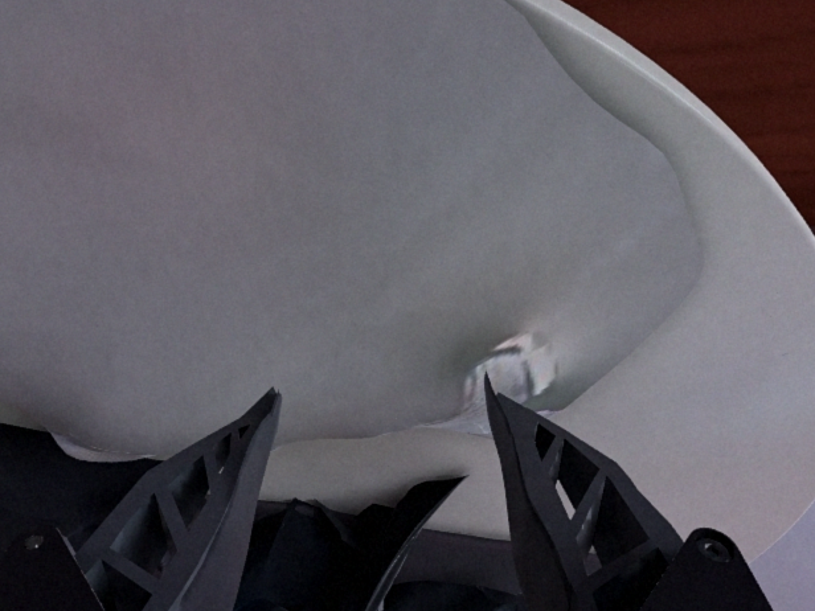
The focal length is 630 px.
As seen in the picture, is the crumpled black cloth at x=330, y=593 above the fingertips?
no
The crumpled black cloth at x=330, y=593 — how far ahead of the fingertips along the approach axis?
5.1 in
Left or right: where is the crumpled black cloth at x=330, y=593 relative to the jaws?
left
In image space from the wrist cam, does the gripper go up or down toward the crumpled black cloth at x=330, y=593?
down
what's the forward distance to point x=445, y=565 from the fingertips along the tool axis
6.9 in
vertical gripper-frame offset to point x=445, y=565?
down: 11.7 in
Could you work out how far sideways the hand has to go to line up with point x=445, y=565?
right: 1.6 in
